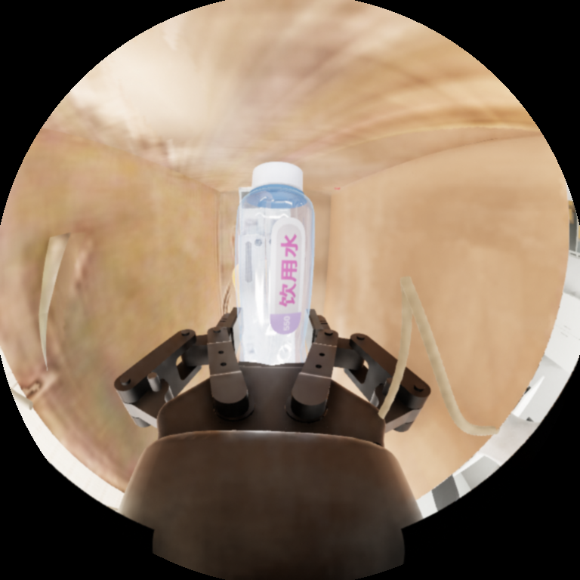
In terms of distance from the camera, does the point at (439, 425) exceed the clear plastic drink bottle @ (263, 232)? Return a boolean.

False

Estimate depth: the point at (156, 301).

11.5 centimetres

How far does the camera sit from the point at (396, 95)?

3.1 centimetres

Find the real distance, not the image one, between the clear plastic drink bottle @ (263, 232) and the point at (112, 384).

11.4 centimetres

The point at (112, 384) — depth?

6.4 centimetres

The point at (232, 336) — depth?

12.1 centimetres

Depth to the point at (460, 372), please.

5.5 centimetres

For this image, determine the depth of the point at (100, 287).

6.3 centimetres

